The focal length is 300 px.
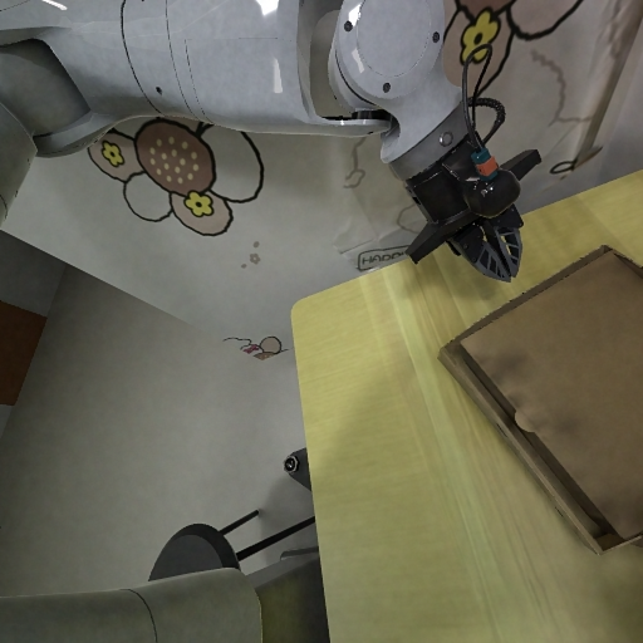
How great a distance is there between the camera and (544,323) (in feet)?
1.133

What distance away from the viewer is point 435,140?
249mm

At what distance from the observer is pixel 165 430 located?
5.369ft

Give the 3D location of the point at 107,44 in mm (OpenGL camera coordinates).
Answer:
(-165, 213, -231)

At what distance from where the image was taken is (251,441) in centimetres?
136.6

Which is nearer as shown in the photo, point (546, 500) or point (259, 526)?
point (546, 500)

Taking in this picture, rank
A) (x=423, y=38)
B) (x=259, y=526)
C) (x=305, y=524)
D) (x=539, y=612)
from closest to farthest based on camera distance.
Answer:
1. (x=423, y=38)
2. (x=539, y=612)
3. (x=305, y=524)
4. (x=259, y=526)

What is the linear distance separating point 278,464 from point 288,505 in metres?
0.159

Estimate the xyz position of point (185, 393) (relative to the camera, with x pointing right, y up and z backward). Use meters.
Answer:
(-0.765, -0.406, -1.683)

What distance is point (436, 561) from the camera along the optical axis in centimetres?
33.8

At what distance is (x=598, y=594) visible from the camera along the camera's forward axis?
27.8cm

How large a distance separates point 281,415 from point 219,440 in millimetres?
364

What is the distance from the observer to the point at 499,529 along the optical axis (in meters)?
0.326

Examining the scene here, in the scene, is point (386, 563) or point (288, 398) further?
point (288, 398)

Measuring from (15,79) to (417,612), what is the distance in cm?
62.2

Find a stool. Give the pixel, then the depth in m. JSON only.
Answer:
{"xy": [173, 561], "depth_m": 0.785}

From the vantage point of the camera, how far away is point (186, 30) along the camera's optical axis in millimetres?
222

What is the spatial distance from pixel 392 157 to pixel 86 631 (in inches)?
15.65
